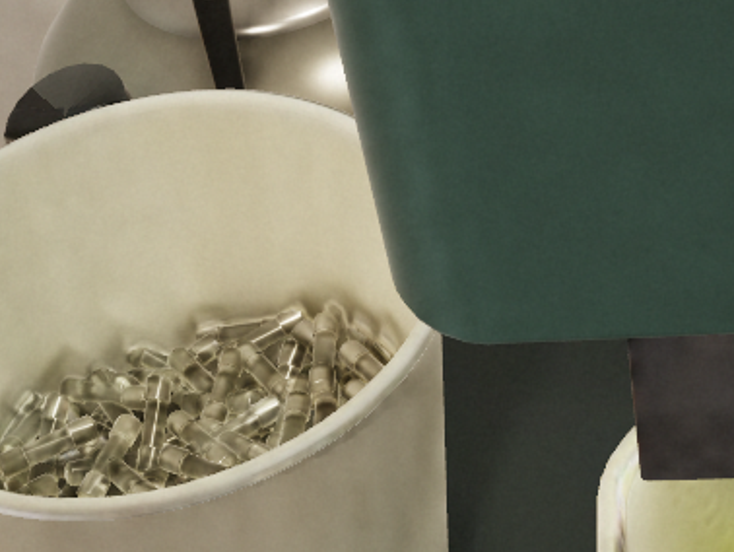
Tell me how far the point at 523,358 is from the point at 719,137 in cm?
33.8

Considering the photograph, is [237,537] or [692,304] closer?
[692,304]

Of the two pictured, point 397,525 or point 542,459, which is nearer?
point 397,525

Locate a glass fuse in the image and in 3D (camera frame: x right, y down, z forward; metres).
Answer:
[10, 463], at (-0.069, 0.036, 0.407)

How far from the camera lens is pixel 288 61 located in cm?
72.4

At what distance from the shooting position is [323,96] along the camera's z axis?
720 mm

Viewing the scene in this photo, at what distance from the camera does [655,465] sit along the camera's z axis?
24.0 cm

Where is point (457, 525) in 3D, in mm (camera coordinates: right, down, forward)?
(18, 51, 434)

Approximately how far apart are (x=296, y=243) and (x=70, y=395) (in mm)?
55

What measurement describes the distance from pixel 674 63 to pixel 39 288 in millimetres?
304

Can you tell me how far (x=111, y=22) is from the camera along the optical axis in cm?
75.6

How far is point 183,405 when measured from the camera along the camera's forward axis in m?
0.425

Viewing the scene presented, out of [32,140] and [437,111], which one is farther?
[32,140]

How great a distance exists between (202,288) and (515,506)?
7.8 cm

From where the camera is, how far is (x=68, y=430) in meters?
0.410

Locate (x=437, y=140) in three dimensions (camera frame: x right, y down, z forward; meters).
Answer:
(0.004, -0.008, 0.134)

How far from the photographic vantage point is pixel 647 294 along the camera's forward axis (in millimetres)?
141

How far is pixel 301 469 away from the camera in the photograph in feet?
1.119
